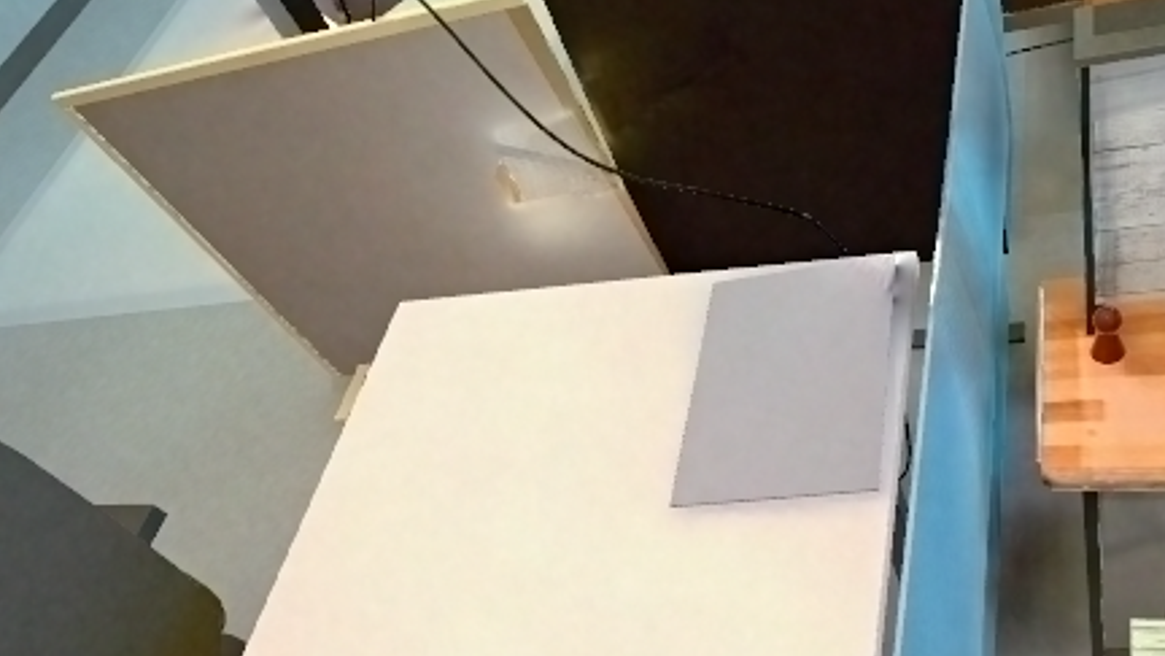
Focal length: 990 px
[request] Range to the flat grey slab at pixel column 748, row 422? Use inches.
[reply] Roughly 39.9 inches
[request] In the real world, how wide is the flat grey slab at pixel column 748, row 422? Use inches.
[reply] Roughly 8.3 inches
